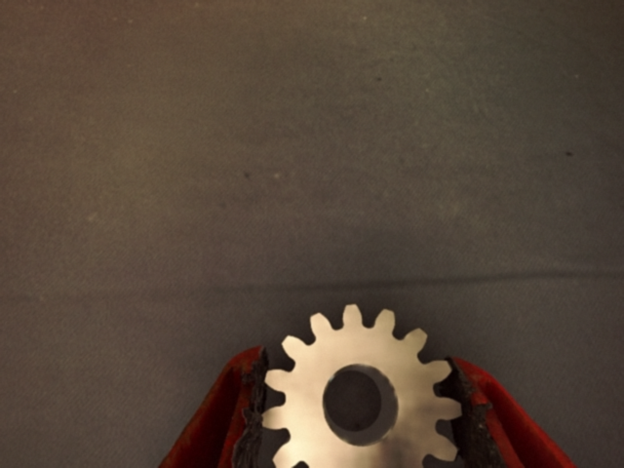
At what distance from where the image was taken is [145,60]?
161 mm

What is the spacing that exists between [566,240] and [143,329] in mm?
153

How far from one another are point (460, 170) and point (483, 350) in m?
0.07

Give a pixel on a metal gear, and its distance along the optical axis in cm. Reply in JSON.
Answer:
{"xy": [317, 363], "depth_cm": 8.4}

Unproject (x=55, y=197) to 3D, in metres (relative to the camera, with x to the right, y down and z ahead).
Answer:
(-0.093, -0.013, 0.140)

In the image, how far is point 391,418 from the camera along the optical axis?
83mm

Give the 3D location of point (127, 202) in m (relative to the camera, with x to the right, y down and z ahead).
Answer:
(-0.067, -0.012, 0.141)

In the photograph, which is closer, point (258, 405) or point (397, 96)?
point (258, 405)

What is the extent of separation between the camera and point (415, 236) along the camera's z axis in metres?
0.14

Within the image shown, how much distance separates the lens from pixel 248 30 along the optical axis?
168mm

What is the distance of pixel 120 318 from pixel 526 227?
147 mm

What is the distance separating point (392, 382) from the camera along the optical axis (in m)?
0.08

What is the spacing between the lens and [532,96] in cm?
16.2

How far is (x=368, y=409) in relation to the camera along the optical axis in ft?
0.40

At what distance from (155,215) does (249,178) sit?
1.43 inches

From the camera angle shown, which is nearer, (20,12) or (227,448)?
(227,448)

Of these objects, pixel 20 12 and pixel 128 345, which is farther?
pixel 20 12

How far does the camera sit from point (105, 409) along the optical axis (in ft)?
0.39
